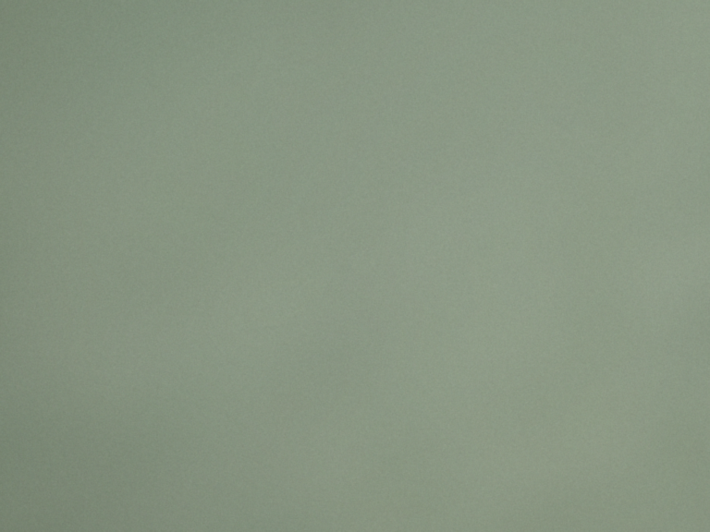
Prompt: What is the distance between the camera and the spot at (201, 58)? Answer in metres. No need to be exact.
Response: 1.9 meters

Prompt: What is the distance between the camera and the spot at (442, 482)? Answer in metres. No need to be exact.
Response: 2.1 meters

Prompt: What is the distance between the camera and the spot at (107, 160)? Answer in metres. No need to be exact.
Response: 1.9 meters

